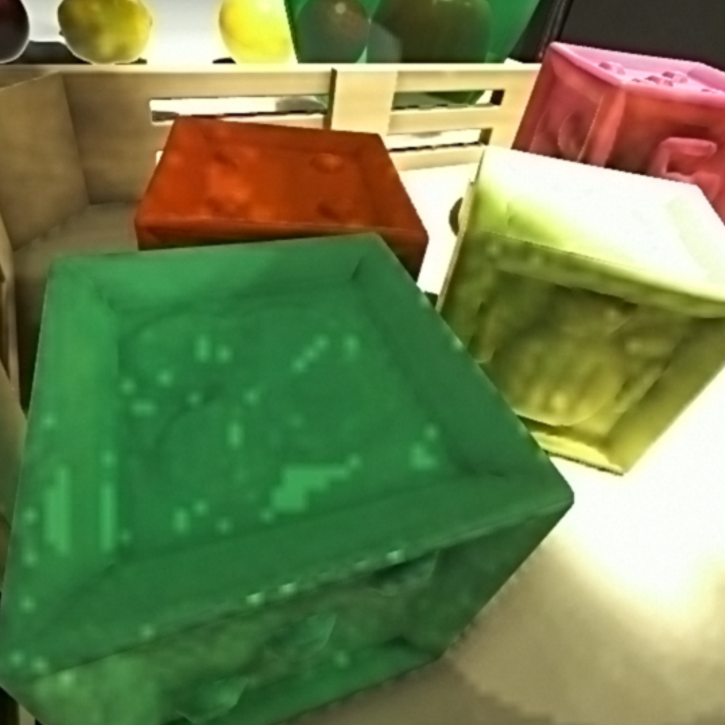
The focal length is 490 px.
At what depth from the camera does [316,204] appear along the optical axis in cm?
10.0

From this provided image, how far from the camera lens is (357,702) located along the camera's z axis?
84 millimetres

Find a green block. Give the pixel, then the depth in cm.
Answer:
(190, 437), 5.4 cm

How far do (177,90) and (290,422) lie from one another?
0.162 meters

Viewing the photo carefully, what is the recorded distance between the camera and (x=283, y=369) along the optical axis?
0.062m

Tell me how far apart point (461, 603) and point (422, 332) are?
0.124ft

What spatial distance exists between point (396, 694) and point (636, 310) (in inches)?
3.16

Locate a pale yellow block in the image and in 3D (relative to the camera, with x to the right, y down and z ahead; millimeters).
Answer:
[628, 337], at (52, -6, 104)

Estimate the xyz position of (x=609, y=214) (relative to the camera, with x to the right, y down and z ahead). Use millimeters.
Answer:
(53, -33, 110)

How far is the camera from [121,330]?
0.212ft

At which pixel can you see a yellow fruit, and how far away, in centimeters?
[97,15], 28.4 centimeters

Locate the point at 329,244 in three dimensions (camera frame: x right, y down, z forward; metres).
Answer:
(-0.006, -0.020, 0.081)

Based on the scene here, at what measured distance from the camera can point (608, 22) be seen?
0.940 m

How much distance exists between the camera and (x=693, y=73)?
16.2 cm

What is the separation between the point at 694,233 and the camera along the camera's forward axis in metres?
0.111

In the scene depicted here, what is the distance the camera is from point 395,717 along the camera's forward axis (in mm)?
84
